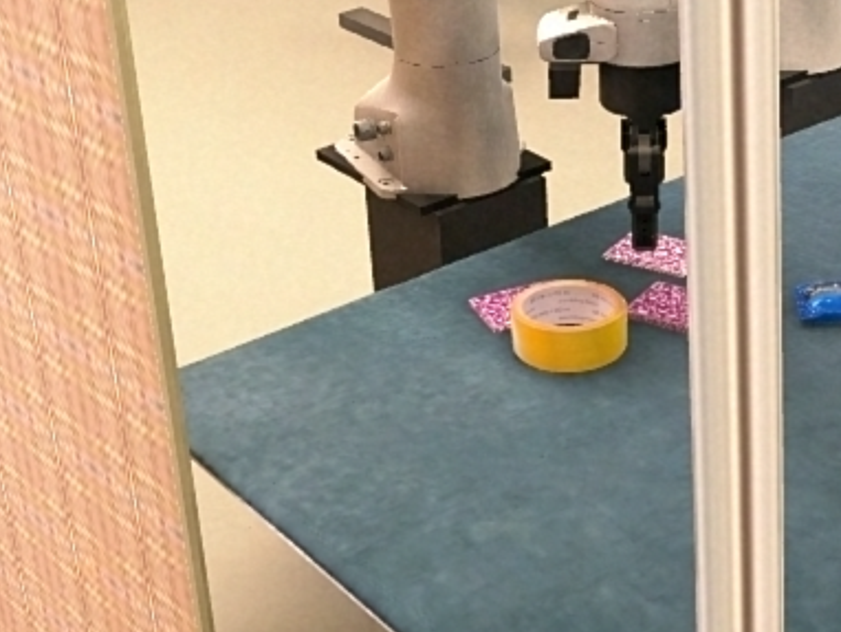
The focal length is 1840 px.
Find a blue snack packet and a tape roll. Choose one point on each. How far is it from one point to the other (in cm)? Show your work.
Blue snack packet: pixel (815, 302), depth ≈ 162.0 cm
Tape roll: pixel (540, 313), depth ≈ 163.9 cm
Gap across the image ≈ 24.1 cm
Depth gap = 163.9 − 162.0 = 1.9 cm
Total distance = √(gap across the image² + depth gap²) = √(24.1² + 1.9²) = 24.2 cm
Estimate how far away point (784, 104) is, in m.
2.132
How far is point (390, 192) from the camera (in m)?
1.911
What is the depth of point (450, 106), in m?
1.870
